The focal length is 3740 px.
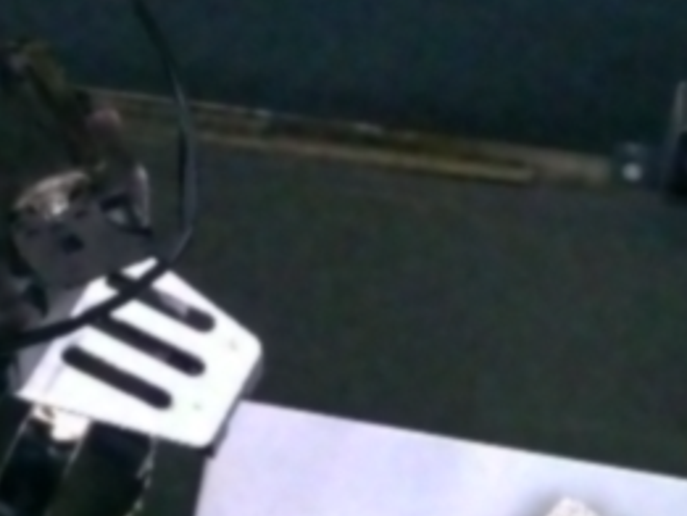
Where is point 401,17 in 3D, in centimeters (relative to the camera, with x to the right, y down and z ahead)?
(2.6, -10.8, 168.7)

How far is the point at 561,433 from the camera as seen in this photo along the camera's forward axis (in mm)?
1425

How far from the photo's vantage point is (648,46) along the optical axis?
1687 mm

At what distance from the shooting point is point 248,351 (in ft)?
3.966

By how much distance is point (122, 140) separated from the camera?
1150 mm

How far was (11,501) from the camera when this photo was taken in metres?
1.342

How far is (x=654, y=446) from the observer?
142.5cm

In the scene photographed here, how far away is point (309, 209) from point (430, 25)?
0.813 feet

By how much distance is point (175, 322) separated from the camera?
47.72 inches

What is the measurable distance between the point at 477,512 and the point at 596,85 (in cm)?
33.0

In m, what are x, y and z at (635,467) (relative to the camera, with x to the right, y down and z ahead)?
(0.111, 0.080, 1.421)

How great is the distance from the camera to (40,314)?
3.849 feet

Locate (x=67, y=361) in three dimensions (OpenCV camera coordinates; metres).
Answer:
(-0.090, 0.034, 1.221)

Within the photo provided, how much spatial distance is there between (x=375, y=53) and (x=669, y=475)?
33.1 centimetres

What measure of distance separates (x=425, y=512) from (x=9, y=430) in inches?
6.34

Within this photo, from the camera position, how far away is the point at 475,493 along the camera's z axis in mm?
1406
